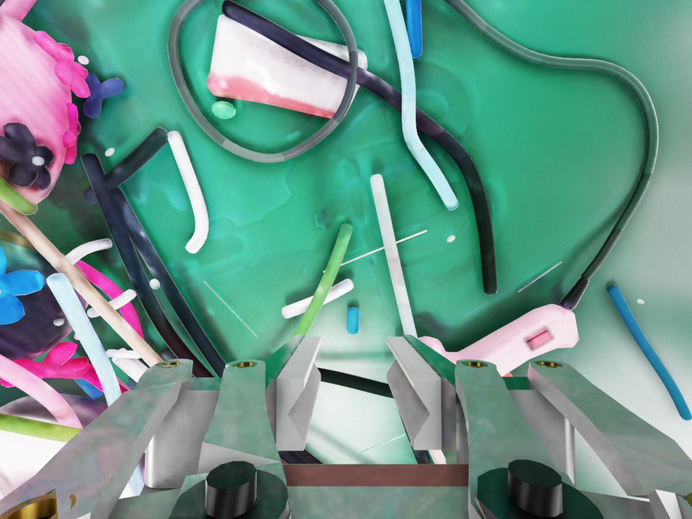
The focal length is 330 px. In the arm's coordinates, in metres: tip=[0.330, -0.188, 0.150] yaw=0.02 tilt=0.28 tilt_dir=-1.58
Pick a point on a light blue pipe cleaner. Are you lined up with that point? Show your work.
Light blue pipe cleaner: at (401, 33)
Where the gripper would land: (352, 305)
Gap right in the picture ≈ 0.024 m
Gap up in the picture ≈ 0.152 m
Picture right, in the arm's axes = (cos(yaw), sin(yaw)) = (cos(0.02), sin(0.02)) = (1.000, 0.020)
Picture up, in the arm's axes = (-sin(yaw), cos(yaw)) = (-0.020, 1.000)
Move = gap right × picture right + gap up × picture up = 0.024 × (1.000, 0.020) + 0.152 × (-0.020, 1.000) = (0.021, 0.152) m
Target = tip + move = (0.330, -0.188) + (0.021, 0.152) = (0.351, -0.036) m
Distance to move = √(0.021² + 0.152²) = 0.153 m
Lined up (within 0.02 m)? 0.153 ≥ 0.02, so no
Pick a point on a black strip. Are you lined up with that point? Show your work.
Black strip: at (476, 192)
Where the gripper would land: (352, 305)
Gap right in the picture ≈ 0.070 m
Gap up in the picture ≈ 0.073 m
Picture right, in the arm's axes = (cos(yaw), sin(yaw)) = (cos(0.02), sin(0.02)) = (1.000, 0.020)
Picture up, in the arm's axes = (-sin(yaw), cos(yaw)) = (-0.020, 1.000)
Move = gap right × picture right + gap up × picture up = 0.070 × (1.000, 0.020) + 0.073 × (-0.020, 1.000) = (0.069, 0.074) m
Target = tip + move = (0.330, -0.188) + (0.069, 0.074) = (0.399, -0.114) m
Distance to move = √(0.069² + 0.074²) = 0.101 m
Lined up (within 0.02 m)? 0.101 ≥ 0.02, so no
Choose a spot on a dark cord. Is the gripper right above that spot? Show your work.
Dark cord: at (633, 81)
Where the gripper would land: (352, 305)
Gap right in the picture ≈ 0.151 m
Gap up in the picture ≈ 0.131 m
Picture right, in the arm's axes = (cos(yaw), sin(yaw)) = (cos(0.02), sin(0.02)) = (1.000, 0.020)
Picture up, in the arm's axes = (-sin(yaw), cos(yaw)) = (-0.020, 1.000)
Move = gap right × picture right + gap up × picture up = 0.151 × (1.000, 0.020) + 0.131 × (-0.020, 1.000) = (0.148, 0.134) m
Target = tip + move = (0.330, -0.188) + (0.148, 0.134) = (0.478, -0.054) m
Distance to move = √(0.148² + 0.134²) = 0.200 m
Lined up (within 0.02 m)? 0.200 ≥ 0.02, so no
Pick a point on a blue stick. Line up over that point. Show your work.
Blue stick: at (622, 308)
Where the gripper would land: (352, 305)
Gap right in the picture ≈ 0.169 m
Gap up in the picture ≈ 0.002 m
Picture right, in the arm's axes = (cos(yaw), sin(yaw)) = (cos(0.02), sin(0.02)) = (1.000, 0.020)
Picture up, in the arm's axes = (-sin(yaw), cos(yaw)) = (-0.020, 1.000)
Move = gap right × picture right + gap up × picture up = 0.169 × (1.000, 0.020) + 0.002 × (-0.020, 1.000) = (0.169, 0.005) m
Target = tip + move = (0.330, -0.188) + (0.169, 0.005) = (0.499, -0.183) m
Distance to move = √(0.169² + 0.005²) = 0.169 m
Lined up before the move (within 0.02 m)? 0.169 ≥ 0.02, so no
